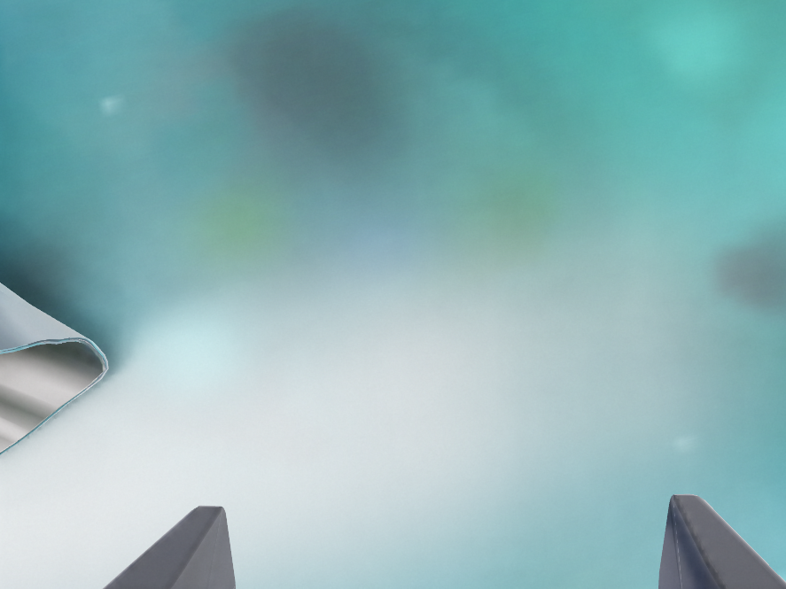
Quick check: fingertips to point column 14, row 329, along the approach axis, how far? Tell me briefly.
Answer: Approx. 3.1 in.
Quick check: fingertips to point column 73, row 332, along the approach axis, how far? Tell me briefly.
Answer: Approx. 3.6 in.
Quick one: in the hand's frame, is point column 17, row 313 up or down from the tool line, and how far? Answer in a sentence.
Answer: The up/down move of the end effector in its own frame that lines it up with point column 17, row 313 is 1.1 in down.
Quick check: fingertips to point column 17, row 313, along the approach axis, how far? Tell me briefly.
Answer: Approx. 3.4 in.
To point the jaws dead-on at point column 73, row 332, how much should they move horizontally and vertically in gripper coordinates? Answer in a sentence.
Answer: The gripper should go 3.1 in left and 1.4 in down.
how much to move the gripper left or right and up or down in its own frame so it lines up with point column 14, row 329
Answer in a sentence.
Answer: The alignment correction needed for point column 14, row 329 in the tool frame is 3.4 in left and 1.1 in down.
